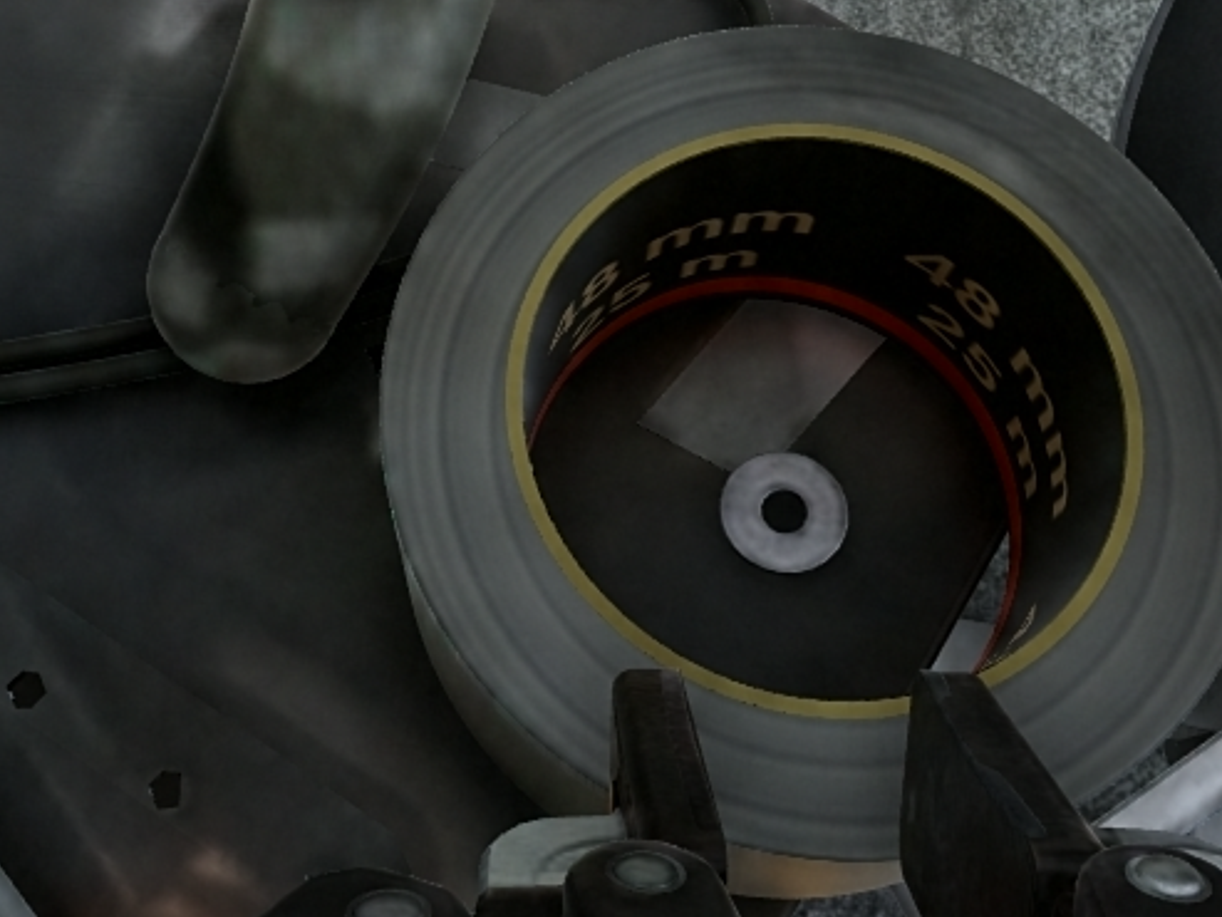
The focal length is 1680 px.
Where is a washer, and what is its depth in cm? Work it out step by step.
Location: (757, 539)
Opposite edges: (719, 513), (847, 513)
Size in the image = 847 - 719 = 128 px
Real size ≈ 2.0 cm
Distance = focal length × real size / size in the image = 1680 × 2.0 / 128 = 26.2 cm
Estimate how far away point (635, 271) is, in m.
0.25
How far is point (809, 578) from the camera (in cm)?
25.6
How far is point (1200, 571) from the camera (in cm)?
20.1
